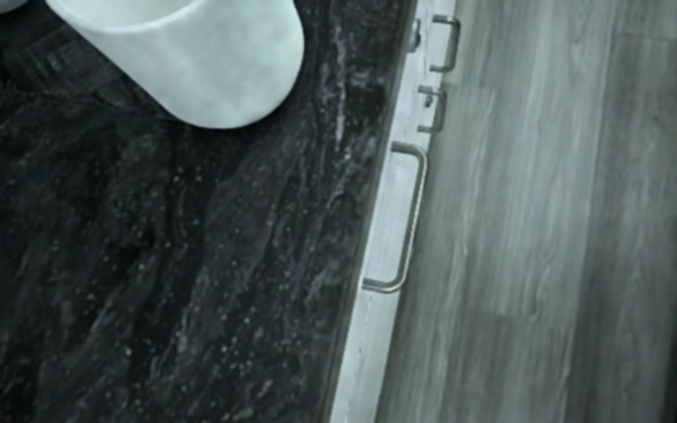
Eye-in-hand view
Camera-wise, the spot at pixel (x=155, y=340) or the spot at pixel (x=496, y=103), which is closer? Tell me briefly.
That would be the spot at pixel (x=155, y=340).
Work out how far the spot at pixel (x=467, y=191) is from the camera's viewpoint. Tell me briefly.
Looks like 1.103 m.
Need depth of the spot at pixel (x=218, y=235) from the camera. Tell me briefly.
0.233 m, roughly.
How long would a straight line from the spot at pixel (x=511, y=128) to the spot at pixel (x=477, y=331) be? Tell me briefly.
Somewhere around 0.450 m.
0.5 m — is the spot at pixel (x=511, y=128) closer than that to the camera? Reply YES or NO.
NO
